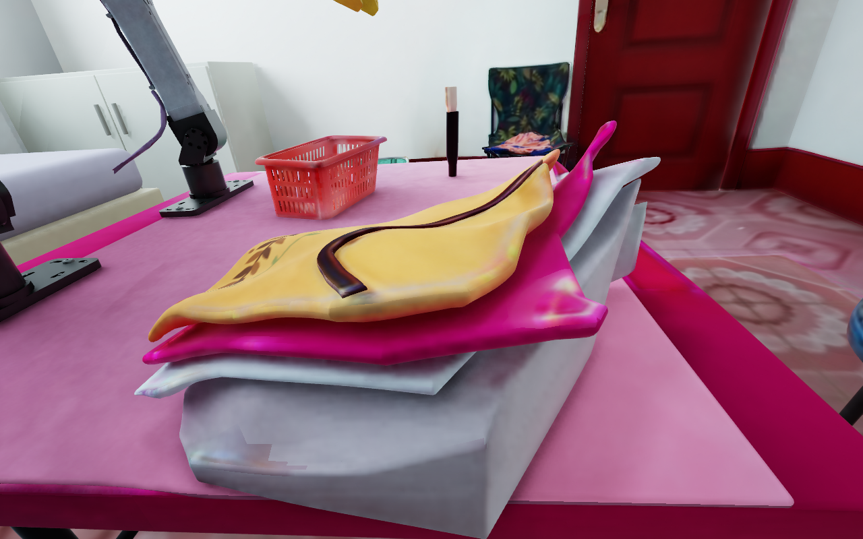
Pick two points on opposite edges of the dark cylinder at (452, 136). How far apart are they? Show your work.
Actual size: about 16.3 cm
Opposite edges: (451, 86), (454, 177)
Apparent size = sqrt((454 - 451)^2 + (177 - 86)^2) = 91 px
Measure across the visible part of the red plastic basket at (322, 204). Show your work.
Actual size: about 18.9 cm
Opposite edges: (271, 195), (377, 161)
Apparent size = sqrt((377 - 271)^2 + (195 - 161)^2) = 111 px
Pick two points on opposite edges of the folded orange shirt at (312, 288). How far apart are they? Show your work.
Actual size: about 25.2 cm
Opposite edges: (149, 340), (548, 215)
Apparent size = sqrt((548 - 149)^2 + (340 - 215)^2) = 418 px
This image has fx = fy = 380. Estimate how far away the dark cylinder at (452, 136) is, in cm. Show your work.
Depth = focal length * actual size / apparent size = 380 * 16.3 / 91 = 68.1 cm
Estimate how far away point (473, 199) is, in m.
0.301
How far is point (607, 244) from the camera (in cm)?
23.0
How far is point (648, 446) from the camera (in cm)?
21.4
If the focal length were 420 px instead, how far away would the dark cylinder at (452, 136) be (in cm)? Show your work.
Depth = focal length * actual size / apparent size = 420 * 16.3 / 91 = 75.2 cm
